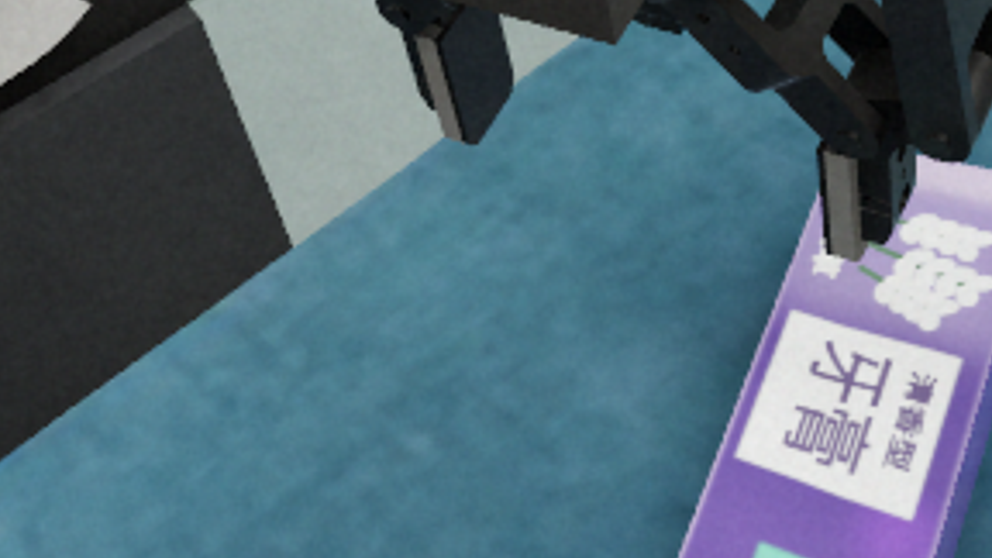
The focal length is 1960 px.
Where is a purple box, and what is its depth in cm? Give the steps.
Location: (842, 363)
Endpoints: (713, 468), (956, 537)
Span in pixels = √((956 − 713)² + (537 − 468)²) = 253 px
True span ≈ 6.1 cm
Depth = focal length × true span / span in pixels = 1960 × 6.1 / 253 = 47.3 cm
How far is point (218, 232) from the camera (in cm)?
73.8
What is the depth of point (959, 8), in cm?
34.1
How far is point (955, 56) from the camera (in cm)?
34.3
